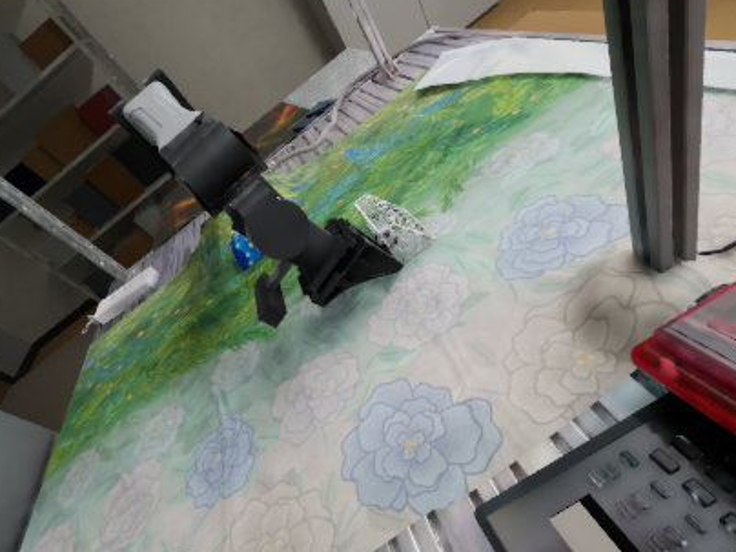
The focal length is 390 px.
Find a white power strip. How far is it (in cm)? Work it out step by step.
Pixel: (143, 285)
Edges: (94, 319), (158, 273)
Size in the image = sqrt((158 - 94)**2 + (319 - 273)**2) = 79 px
Actual size ~ 19.9 cm
Depth = focal length * actual size / size in the image = 390 * 19.9 / 79 = 98.2 cm
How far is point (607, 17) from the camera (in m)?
0.20
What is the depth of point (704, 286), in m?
0.30
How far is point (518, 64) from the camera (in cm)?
68.6
